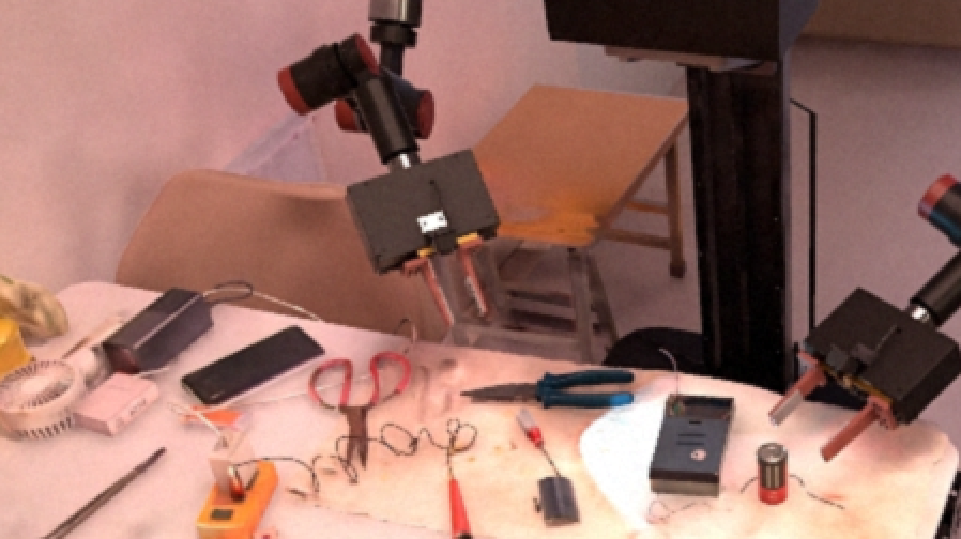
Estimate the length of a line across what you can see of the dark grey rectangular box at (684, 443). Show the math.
Real size ≈ 7.8 cm
Edge pixels: (657, 438), (727, 452)
Apparent size = √((727 − 657)² + (452 − 438)²) = 71 px
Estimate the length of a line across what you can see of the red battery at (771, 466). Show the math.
Real size ≈ 6.4 cm
Edge pixels: (771, 443), (771, 504)
Apparent size = 504 − 443 = 61 px
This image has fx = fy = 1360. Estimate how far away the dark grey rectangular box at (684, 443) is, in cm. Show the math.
Distance from the camera = focal length × real size ÷ apparent size = 1360 × 7.8 ÷ 71 = 149.4 cm
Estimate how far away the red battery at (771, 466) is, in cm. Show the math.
Distance from the camera = focal length × real size ÷ apparent size = 1360 × 6.4 ÷ 61 = 142.7 cm
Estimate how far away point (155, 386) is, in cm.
160.5
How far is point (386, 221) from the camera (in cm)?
141.9
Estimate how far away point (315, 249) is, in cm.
191.0
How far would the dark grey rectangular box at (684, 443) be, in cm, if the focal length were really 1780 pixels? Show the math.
Distance from the camera = focal length × real size ÷ apparent size = 1780 × 7.8 ÷ 71 = 195.5 cm
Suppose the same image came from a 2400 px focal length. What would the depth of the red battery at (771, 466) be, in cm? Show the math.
Distance from the camera = focal length × real size ÷ apparent size = 2400 × 6.4 ÷ 61 = 251.8 cm
